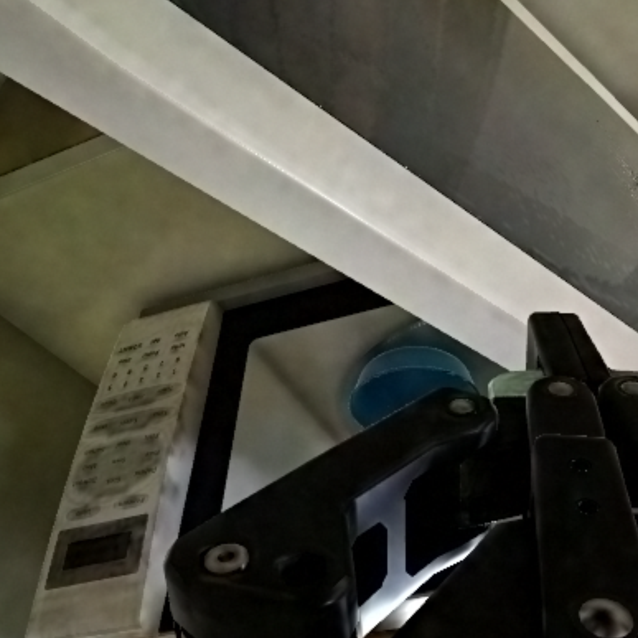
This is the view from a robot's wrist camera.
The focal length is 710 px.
Estimate how far the surface at <470, 315> lies from the surface at <322, 480> in the physical scene. (in cm) Answer: 13.5 cm
how far away is the surface at <571, 259> from the surface at <492, 248>
(in cm) Answer: 5.1 cm
Work out how far the surface at <399, 515> is from the surface at <576, 295>. (in cm) Answer: 17.9 cm
For this image, determine the depth of the surface at <576, 295>. (in cm) Answer: 25.8 cm
If I'm looking through this camera, how far away is the surface at <399, 515>, in cm? Answer: 10.6 cm
So how far away from us is the surface at <571, 259> in this picture, in cm? Answer: 26.7 cm
Which of the surface at <470, 315> and the surface at <322, 480> is at the greater distance from the camera? Answer: The surface at <470, 315>
What's the depth of the surface at <503, 300> in this frame, in cm? Answer: 22.4 cm
